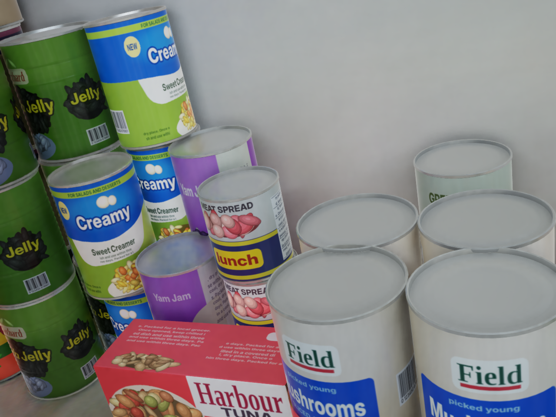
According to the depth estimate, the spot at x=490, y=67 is 50.6 cm from the camera.
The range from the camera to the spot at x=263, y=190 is 46.5 cm.
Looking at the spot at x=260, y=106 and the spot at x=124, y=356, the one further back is the spot at x=260, y=106.
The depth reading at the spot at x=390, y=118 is 55.6 cm.
